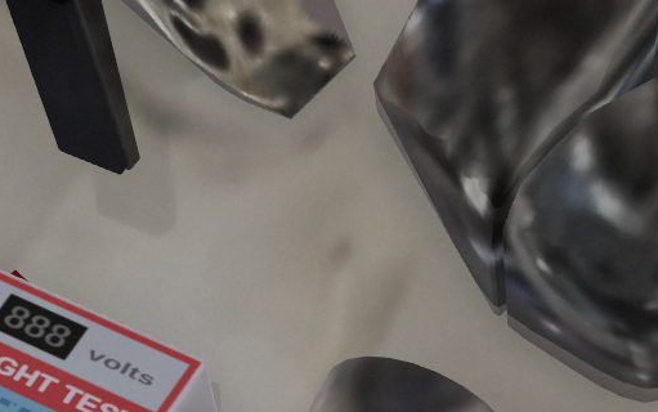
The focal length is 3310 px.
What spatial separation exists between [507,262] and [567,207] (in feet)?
0.094

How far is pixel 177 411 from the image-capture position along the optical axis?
0.836 metres

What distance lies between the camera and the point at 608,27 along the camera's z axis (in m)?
0.873

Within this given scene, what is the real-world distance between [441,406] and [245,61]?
0.156 m

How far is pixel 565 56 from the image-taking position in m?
0.867

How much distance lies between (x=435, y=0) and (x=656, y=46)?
2.43 inches

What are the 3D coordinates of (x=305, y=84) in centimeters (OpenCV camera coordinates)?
(-0.6, -3.4, 93.0)

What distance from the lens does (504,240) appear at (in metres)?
0.850

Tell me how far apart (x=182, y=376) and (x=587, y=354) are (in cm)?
10.5

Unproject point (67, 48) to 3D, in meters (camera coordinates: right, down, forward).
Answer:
(-0.063, -0.038, 0.795)

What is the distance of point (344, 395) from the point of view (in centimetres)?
81.3

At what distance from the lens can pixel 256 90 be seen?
927 mm

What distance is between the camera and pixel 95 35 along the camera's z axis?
0.794 metres

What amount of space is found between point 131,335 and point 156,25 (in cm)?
13.0

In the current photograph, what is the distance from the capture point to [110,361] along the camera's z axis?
2.776 ft

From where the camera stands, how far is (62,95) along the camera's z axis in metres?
0.814

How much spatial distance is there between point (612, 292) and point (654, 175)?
35 millimetres

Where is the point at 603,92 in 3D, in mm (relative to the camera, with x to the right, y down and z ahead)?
(71, -30, 865)
